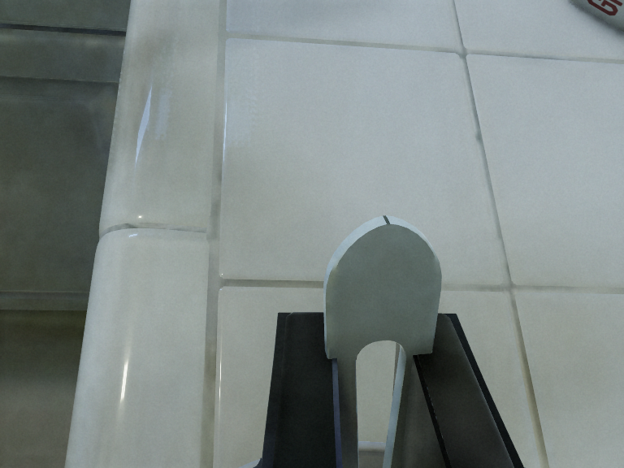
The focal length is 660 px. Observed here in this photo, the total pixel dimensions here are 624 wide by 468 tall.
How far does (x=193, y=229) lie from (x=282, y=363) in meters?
0.162

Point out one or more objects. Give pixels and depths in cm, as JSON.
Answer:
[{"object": "spoon", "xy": [402, 298], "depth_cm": 7.1}]

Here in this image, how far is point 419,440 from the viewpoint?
2.78 inches

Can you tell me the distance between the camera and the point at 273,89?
26.4 cm

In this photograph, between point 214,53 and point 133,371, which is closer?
point 133,371

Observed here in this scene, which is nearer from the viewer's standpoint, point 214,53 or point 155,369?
point 155,369

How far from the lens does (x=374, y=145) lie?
257 mm

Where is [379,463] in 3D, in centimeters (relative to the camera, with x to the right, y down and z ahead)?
(1.5, 5.1, 14.5)

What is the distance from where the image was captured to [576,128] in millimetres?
274

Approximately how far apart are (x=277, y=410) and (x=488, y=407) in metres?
0.021

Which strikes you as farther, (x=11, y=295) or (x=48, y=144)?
(x=11, y=295)

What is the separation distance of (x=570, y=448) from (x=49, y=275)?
869mm

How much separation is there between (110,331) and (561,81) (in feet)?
0.698

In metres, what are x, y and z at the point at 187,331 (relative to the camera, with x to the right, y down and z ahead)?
(-0.040, 0.031, 0.211)

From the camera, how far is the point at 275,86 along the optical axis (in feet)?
0.869

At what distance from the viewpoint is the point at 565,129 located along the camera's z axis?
27.3 cm

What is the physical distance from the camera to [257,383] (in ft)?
0.676

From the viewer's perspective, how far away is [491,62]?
0.940 ft
